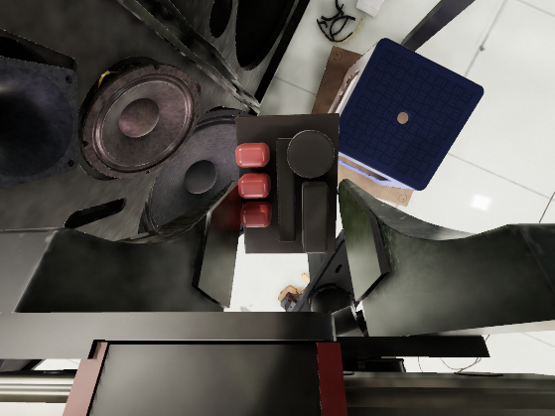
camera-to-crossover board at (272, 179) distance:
15 cm.
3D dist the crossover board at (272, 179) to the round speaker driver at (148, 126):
27 cm.
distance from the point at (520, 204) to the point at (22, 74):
127 cm.
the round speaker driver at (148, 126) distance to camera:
34 cm.
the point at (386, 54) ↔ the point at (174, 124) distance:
45 cm.
